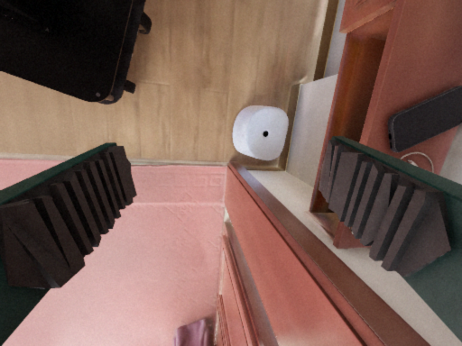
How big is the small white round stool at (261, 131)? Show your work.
Physical span ≈ 29.0 cm
Edges: (233, 125), (285, 137)
Span in the image = √((285 - 233)² + (137 - 125)²) = 53 px
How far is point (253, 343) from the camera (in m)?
0.61
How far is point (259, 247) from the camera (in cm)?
60.0
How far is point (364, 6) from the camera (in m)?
0.40
